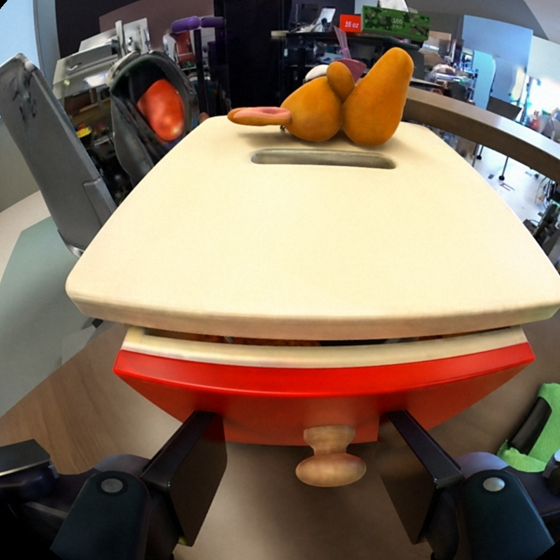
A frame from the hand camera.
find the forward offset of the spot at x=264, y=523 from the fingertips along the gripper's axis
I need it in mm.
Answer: 24 mm
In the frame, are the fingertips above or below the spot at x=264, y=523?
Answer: above
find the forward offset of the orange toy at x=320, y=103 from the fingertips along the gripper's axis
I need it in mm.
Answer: 11 mm
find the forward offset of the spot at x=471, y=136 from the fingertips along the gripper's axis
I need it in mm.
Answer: 52 mm
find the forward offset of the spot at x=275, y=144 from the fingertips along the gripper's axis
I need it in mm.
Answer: 30 mm
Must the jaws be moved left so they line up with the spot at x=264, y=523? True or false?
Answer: true
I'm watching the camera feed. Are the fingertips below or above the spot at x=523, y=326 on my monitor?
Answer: below
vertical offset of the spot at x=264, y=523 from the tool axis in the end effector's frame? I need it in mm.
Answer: down by 73 mm
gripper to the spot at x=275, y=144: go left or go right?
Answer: left
